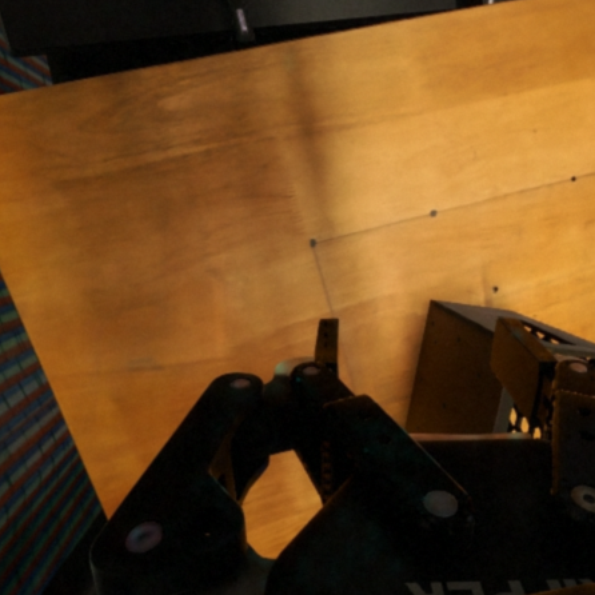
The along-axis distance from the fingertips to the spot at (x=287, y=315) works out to 6.8 in.
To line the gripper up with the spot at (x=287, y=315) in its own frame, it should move 2.8 in to the left and 2.5 in down.
